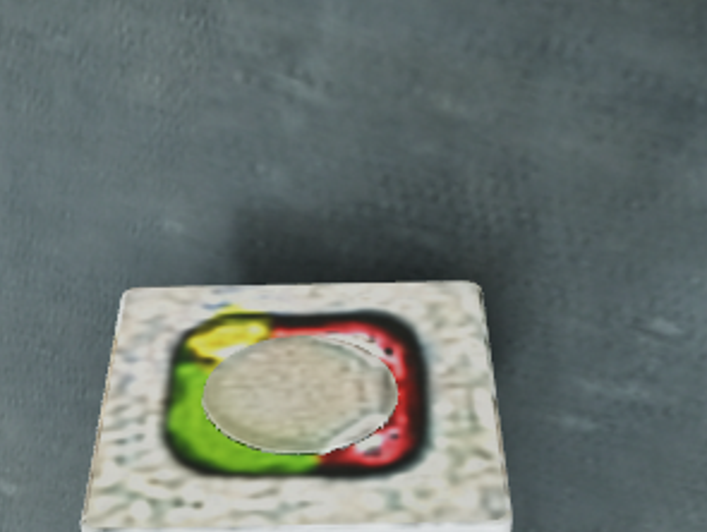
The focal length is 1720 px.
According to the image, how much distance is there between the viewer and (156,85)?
0.18 metres

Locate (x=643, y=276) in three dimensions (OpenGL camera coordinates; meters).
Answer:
(0.031, -0.001, -0.187)

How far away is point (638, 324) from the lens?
7.48 inches

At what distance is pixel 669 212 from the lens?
0.18 m

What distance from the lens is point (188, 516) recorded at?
5.60 inches

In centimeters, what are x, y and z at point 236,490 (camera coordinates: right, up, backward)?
(-1.0, -1.9, -14.5)

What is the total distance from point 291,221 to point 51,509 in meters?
0.05

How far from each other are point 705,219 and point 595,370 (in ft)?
0.07

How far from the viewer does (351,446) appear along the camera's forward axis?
15.0cm

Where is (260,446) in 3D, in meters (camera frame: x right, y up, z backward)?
(-0.008, -0.016, -0.149)

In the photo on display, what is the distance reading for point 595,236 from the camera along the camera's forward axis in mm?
184

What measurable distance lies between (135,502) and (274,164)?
4.9 centimetres

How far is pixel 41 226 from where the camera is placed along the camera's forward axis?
18.6cm

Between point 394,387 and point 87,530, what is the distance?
32 millimetres

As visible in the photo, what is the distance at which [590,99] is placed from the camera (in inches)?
6.92

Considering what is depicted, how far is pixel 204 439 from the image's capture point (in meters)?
0.15
